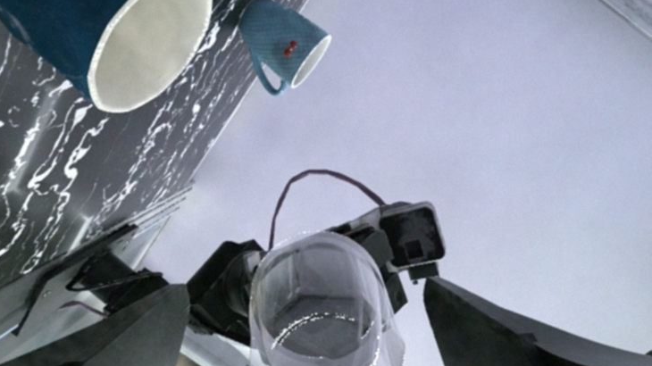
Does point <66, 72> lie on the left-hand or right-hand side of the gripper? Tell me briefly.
Left for point <66, 72>.

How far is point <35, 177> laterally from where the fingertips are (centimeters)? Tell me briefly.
About 25cm left, I think.

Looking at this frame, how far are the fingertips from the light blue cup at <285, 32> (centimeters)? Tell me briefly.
The fingertips are 43cm from the light blue cup at <285, 32>.

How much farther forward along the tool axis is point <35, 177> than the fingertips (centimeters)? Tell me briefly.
About 22cm along the axis.

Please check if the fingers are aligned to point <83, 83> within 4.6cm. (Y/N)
N

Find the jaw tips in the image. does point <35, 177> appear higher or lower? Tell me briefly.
In the image, point <35, 177> appears higher than the jaw tips.

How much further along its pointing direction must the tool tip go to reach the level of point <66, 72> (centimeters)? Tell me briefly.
Approx. 10cm.

